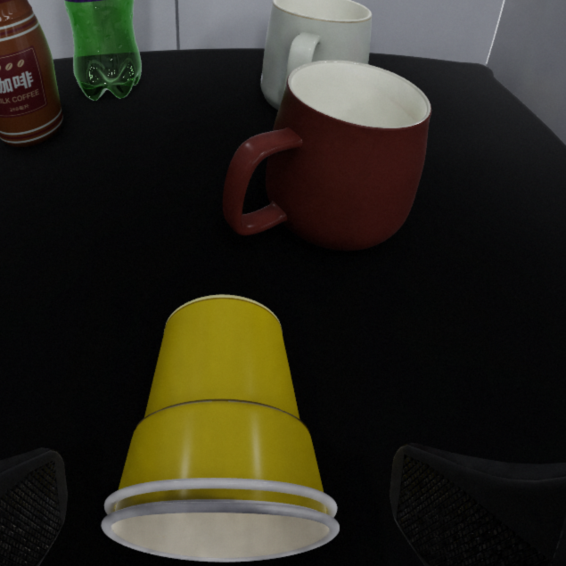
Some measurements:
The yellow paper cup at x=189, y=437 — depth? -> Around 12 centimeters.
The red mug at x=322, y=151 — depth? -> Around 21 centimeters.
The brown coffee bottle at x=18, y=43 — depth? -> Around 23 centimeters.
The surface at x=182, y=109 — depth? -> Around 35 centimeters.
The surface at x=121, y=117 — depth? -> Around 33 centimeters.
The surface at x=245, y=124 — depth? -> Around 34 centimeters.
